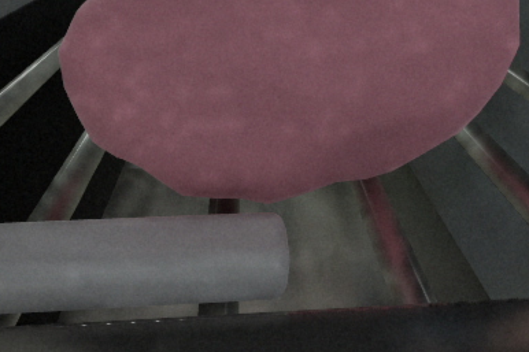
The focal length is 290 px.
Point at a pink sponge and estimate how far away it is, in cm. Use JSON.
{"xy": [267, 59], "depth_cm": 6.5}
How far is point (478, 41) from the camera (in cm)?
7.7
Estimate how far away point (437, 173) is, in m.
0.407
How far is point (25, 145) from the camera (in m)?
0.233
